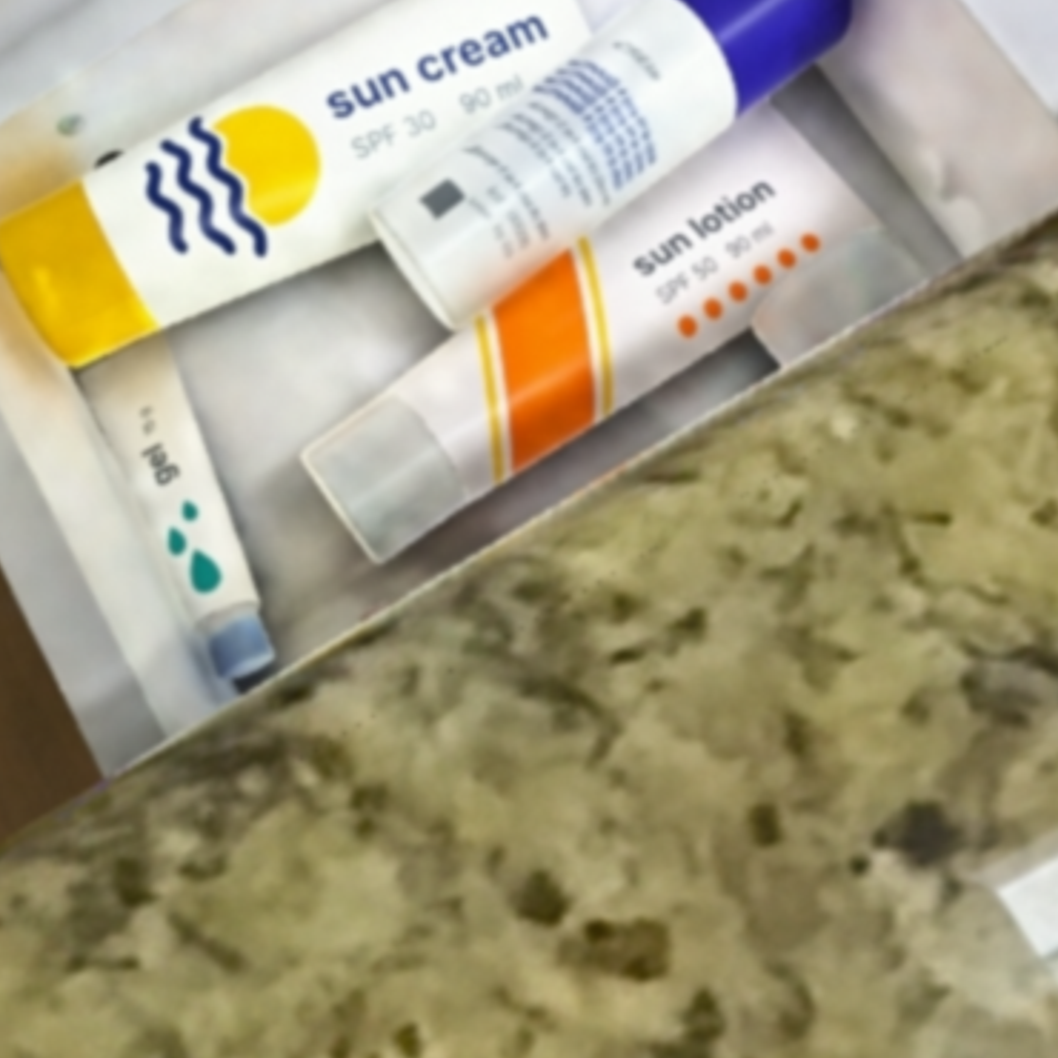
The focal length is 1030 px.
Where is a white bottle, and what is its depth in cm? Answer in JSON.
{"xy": [590, 167], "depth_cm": 23.5}
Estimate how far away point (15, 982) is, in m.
0.137
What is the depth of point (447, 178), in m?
0.236
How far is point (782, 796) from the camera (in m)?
0.125
